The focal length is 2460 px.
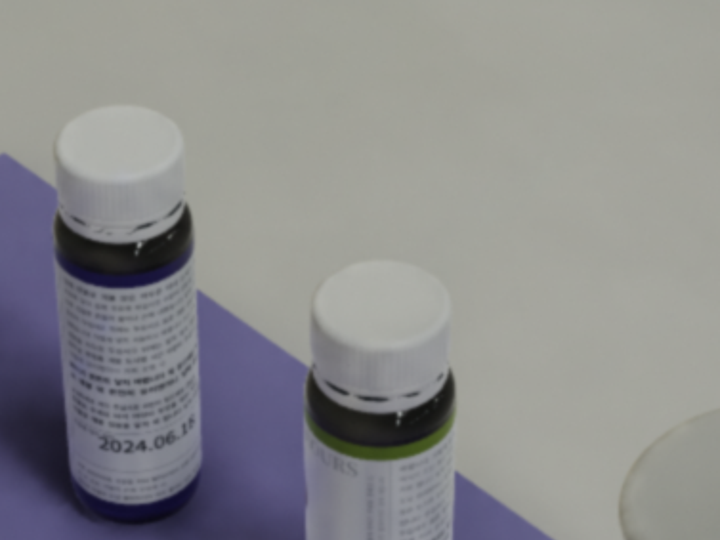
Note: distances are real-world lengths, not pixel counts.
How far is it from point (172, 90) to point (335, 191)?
0.05m

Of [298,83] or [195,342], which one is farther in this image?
[298,83]

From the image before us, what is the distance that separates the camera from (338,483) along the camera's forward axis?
0.38 m

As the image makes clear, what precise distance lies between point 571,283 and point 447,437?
0.13 meters

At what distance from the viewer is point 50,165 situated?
0.53 m

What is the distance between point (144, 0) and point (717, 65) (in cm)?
13.6

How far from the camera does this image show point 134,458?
0.43 metres

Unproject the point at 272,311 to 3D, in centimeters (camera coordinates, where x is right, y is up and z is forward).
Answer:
(-1.8, -0.8, 49.5)

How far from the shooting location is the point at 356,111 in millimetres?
550

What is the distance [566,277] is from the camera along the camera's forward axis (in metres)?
0.50

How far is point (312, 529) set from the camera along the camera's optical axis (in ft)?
1.29

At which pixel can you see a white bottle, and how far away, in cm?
(409,476), 37.8 cm

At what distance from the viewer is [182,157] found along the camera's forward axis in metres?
0.40

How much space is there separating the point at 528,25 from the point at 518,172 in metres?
0.06

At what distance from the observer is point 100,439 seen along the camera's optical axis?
43.0cm

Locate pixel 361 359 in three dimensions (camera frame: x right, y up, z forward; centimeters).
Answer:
(0.0, -1.3, 36.4)

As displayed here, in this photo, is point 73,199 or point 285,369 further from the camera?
point 285,369

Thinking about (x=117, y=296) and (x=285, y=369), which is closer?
(x=117, y=296)
